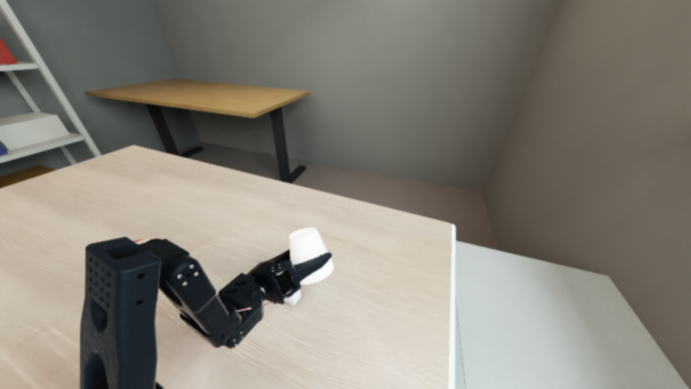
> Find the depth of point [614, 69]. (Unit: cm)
84.9
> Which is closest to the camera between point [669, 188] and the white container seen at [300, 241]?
white container seen at [300, 241]
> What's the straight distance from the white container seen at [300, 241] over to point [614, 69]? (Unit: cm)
128.2
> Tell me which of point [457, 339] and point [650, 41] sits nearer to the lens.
point [457, 339]
